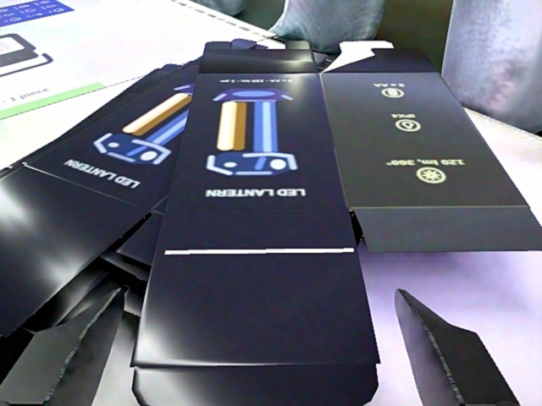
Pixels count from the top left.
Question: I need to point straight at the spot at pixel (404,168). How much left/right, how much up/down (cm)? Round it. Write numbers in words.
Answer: Six centimetres to the right / two centimetres up

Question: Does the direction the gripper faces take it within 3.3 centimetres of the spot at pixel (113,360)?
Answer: No

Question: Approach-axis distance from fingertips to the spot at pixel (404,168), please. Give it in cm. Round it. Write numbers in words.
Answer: Seven centimetres

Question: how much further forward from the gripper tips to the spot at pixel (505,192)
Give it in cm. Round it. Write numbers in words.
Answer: Six centimetres

